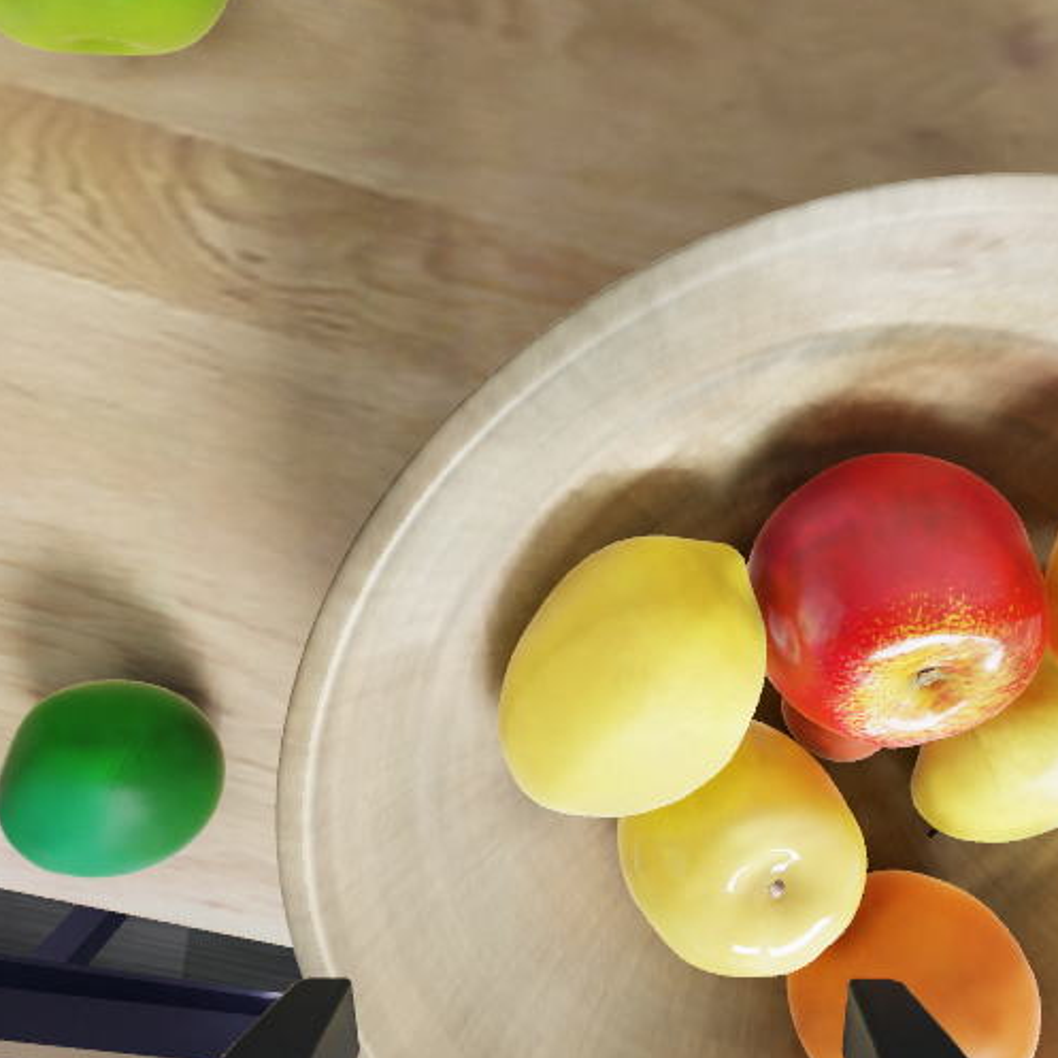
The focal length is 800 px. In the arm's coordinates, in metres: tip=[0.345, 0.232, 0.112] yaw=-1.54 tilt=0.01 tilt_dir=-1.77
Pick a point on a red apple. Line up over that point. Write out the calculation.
Red apple: at (873, 603)
Where the gripper would land: (608, 780)
Gap right in the picture ≈ 0.065 m
Gap up in the picture ≈ 0.046 m
Picture right, in the arm's axes = (cos(yaw), sin(yaw)) = (cos(-1.54), sin(-1.54)) = (0.031, -1.000)
Picture up, in the arm's axes = (-sin(yaw), cos(yaw)) = (1.000, 0.031)
Move = gap right × picture right + gap up × picture up = 0.065 × (0.031, -1.000) + 0.046 × (1.000, 0.031) = (0.048, -0.064) m
Target = tip + move = (0.345, 0.232) + (0.048, -0.064) = (0.393, 0.168) m
Length of the move = √(0.048² + (-0.064)²) = 0.080 m
Lined up before moving (within 0.02 m)? 0.080 ≥ 0.02, so no
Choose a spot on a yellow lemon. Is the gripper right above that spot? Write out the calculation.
Yellow lemon: at (620, 682)
Where the gripper would land: (608, 780)
Gap right in the picture ≈ 0.003 m
Gap up in the picture ≈ 0.029 m
Picture right, in the arm's axes = (cos(yaw), sin(yaw)) = (cos(-1.54), sin(-1.54)) = (0.031, -1.000)
Picture up, in the arm's axes = (-sin(yaw), cos(yaw)) = (1.000, 0.031)
Move = gap right × picture right + gap up × picture up = 0.003 × (0.031, -1.000) + 0.029 × (1.000, 0.031) = (0.029, -0.002) m
Target = tip + move = (0.345, 0.232) + (0.029, -0.002) = (0.374, 0.230) m
Length of the move = √(0.029² + (-0.002)²) = 0.029 m
Lined up (within 0.02 m)? 0.029 ≥ 0.02, so no
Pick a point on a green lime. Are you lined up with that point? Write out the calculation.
Green lime: at (105, 750)
Where the gripper would land: (608, 780)
Gap right in the picture ≈ -0.156 m
Gap up in the picture ≈ -0.016 m, after correcting for the viewing angle (in raw pixels, the point is above the landing spot)
Picture right, in the arm's axes = (cos(yaw), sin(yaw)) = (cos(-1.54), sin(-1.54)) = (0.031, -1.000)
Picture up, in the arm's axes = (-sin(yaw), cos(yaw)) = (1.000, 0.031)
Move = gap right × picture right + gap up × picture up = -0.156 × (0.031, -1.000) + (-0.016) × (1.000, 0.031) = (-0.021, 0.156) m
Target = tip + move = (0.345, 0.232) + (-0.021, 0.156) = (0.324, 0.388) m
Length of the move = √((-0.021)² + 0.156²) = 0.157 m
Lined up (within 0.02 m)? 0.157 ≥ 0.02, so no
